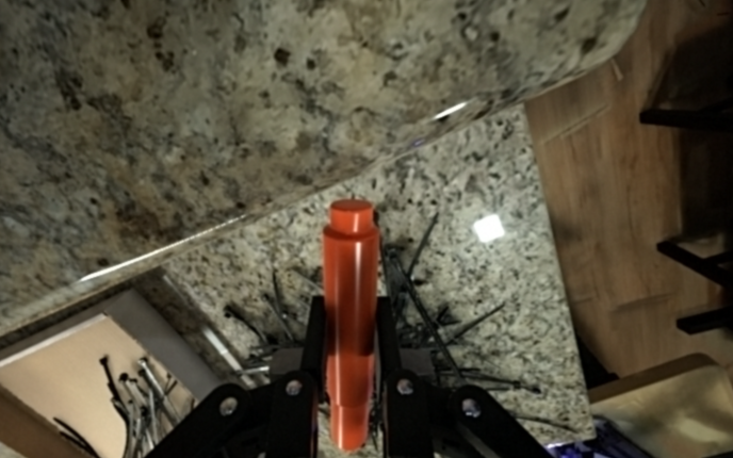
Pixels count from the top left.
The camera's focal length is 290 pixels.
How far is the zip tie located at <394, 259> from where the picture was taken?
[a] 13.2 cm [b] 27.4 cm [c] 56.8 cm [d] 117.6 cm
[b] 27.4 cm
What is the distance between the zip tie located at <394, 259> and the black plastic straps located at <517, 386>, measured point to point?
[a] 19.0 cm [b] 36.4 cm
[a] 19.0 cm
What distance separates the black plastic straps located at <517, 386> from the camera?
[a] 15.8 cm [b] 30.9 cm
[b] 30.9 cm
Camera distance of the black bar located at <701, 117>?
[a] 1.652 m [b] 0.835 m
[b] 0.835 m
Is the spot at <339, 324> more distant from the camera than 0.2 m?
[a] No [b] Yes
[a] No
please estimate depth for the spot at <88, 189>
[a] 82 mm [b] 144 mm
[b] 144 mm
